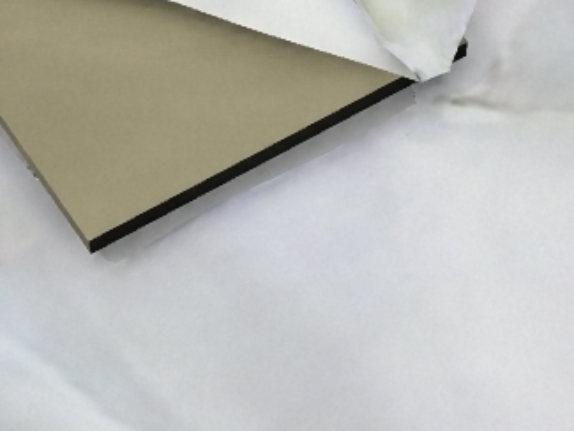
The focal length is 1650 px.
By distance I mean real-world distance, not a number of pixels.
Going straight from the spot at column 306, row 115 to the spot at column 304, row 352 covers 5 cm.
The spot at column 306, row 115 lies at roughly 33 cm from the camera.
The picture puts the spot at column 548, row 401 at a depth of 29 cm.
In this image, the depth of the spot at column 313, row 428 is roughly 29 cm.
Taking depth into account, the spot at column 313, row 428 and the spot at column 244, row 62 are 8 cm apart.
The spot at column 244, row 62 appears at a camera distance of 34 cm.
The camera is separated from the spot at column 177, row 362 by 30 cm.
